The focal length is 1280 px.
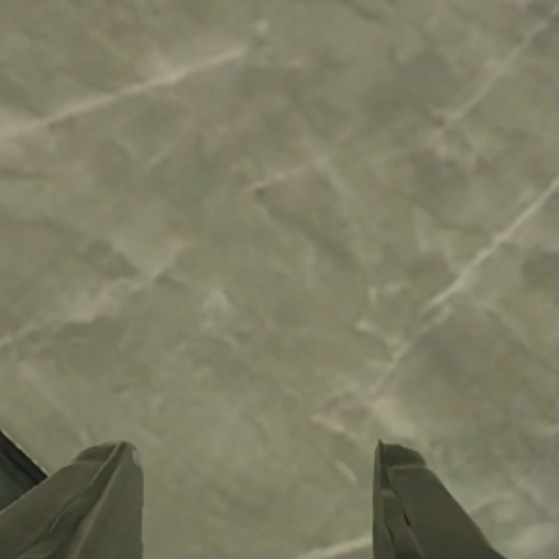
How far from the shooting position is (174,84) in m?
0.241

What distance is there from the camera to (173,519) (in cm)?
26.1

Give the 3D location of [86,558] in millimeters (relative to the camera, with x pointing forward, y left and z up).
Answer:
(117, 17, -25)

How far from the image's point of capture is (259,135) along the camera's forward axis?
243 mm

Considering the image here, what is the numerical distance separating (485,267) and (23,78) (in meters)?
0.093

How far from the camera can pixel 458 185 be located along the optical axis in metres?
0.243

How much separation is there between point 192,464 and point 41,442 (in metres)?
0.030

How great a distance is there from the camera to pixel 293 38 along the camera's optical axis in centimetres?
23.8

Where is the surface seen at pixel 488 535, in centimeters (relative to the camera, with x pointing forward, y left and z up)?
(25.8, -4.3, -5.2)

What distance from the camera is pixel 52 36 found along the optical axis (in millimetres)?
241

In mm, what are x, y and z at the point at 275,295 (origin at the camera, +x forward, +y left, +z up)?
(249, 1, -3)

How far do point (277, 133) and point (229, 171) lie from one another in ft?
0.038

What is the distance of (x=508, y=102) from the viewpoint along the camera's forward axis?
0.783ft

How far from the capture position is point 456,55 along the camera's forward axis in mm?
237

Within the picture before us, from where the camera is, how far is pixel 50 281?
251 millimetres
